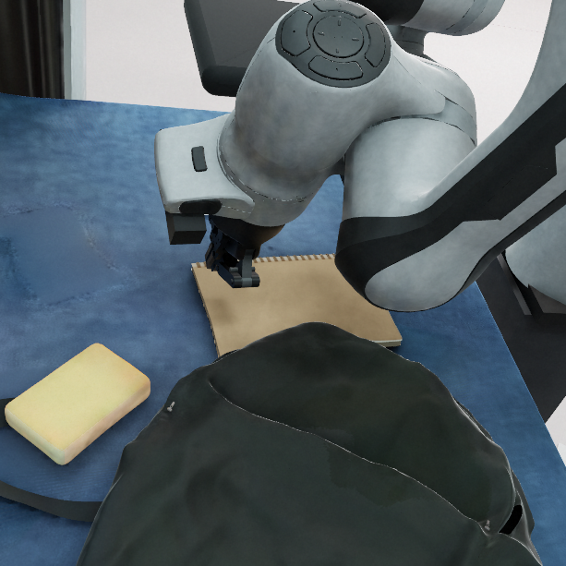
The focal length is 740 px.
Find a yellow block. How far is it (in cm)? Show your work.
Location: (81, 397)
Opposite edges: (29, 440), (126, 361)
Size in the image = sqrt((126 - 29)**2 + (440 - 361)**2) = 125 px
True size ~ 10.9 cm
Distance from the camera = focal length * true size / size in the image = 740 * 10.9 / 125 = 64.5 cm
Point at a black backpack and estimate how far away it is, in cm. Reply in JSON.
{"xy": [323, 565], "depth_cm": 56.2}
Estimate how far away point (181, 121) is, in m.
1.021
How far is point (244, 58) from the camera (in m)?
1.677
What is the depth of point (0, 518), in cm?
57.6
